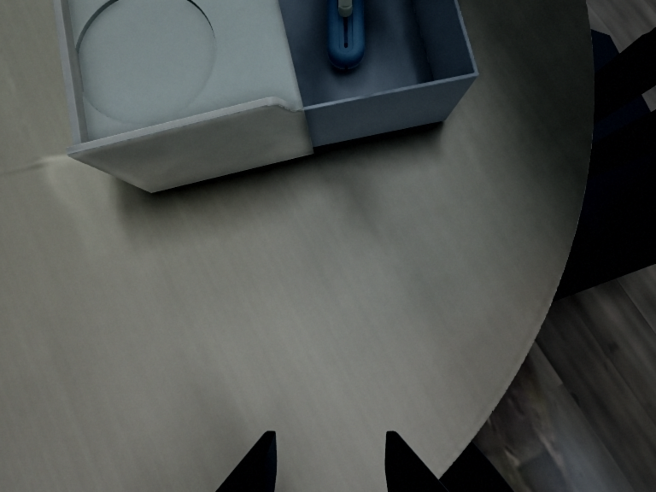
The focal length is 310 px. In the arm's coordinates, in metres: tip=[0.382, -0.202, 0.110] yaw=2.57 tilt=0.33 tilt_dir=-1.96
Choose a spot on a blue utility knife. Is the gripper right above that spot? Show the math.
Blue utility knife: at (348, 38)
Spot straight below the gripper: (341, 343)
Error right in the image ~ 0.008 m
Error up in the image ~ 0.244 m
Image right, in the arm's axes = (cos(yaw), sin(yaw)) = (cos(2.57), sin(2.57)) = (-0.841, 0.541)
Image up, in the arm's axes = (-sin(yaw), cos(yaw)) = (-0.541, -0.841)
Move = error right * image right + error up * image up = 0.008 * (-0.841, 0.541) + 0.244 * (-0.541, -0.841) = (-0.139, -0.201) m
New position = tip + move = (0.382, -0.202) + (-0.139, -0.201) = (0.243, -0.403) m
Distance to move = sqrt((-0.139)**2 + (-0.201)**2) = 0.244 m
Lined up (within 0.02 m)? 0.244 >= 0.02, so no
